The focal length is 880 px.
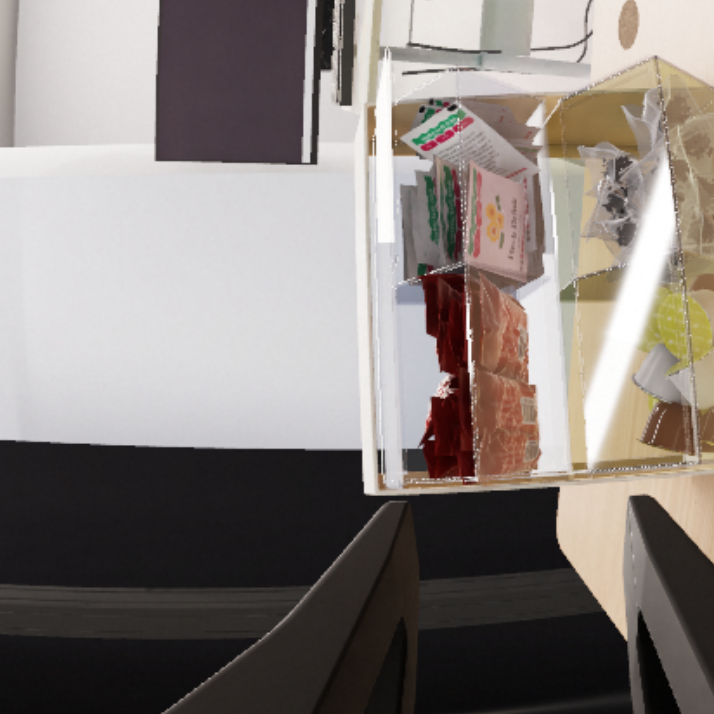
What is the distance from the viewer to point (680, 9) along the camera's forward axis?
61.7 centimetres

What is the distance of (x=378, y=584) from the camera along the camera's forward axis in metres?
0.087

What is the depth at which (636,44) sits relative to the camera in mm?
702

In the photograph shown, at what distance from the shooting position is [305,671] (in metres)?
0.070

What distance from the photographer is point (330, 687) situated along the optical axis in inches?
2.69

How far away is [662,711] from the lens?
91 mm
